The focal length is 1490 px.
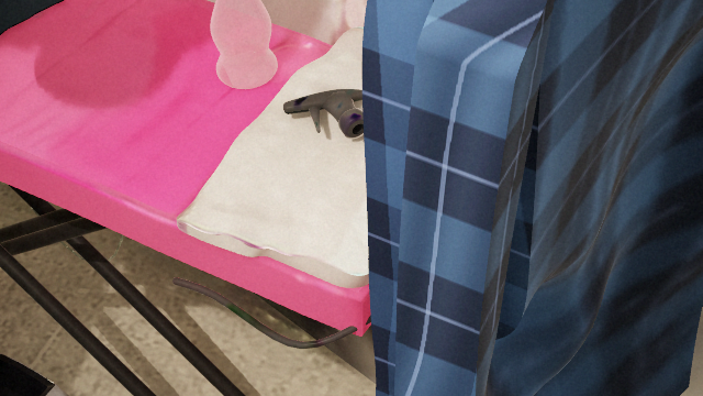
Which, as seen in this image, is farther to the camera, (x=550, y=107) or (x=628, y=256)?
(x=628, y=256)

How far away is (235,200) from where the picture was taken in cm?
148.6

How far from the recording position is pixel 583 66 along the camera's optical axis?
3.000ft

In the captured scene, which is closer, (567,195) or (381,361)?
(567,195)

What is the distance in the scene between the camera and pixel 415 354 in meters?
0.99

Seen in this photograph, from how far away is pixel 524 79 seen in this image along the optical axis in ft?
2.70

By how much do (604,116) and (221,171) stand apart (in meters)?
0.59

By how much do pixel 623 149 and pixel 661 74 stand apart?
0.217 ft

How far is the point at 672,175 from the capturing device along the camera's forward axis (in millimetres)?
1337

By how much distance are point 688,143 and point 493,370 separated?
27.3 cm

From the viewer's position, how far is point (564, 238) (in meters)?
1.08

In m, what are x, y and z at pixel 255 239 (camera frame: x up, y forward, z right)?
(-0.040, 1.463, -0.094)

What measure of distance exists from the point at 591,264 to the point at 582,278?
1.7cm

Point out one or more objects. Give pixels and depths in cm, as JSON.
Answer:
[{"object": "translucent pink bottle", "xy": [248, 51], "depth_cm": 160.7}]

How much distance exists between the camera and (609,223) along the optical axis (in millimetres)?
1270

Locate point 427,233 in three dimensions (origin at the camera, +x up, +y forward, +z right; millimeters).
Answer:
(-22, 917, 47)

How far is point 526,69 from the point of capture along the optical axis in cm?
81.9

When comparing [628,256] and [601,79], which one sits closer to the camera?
[601,79]
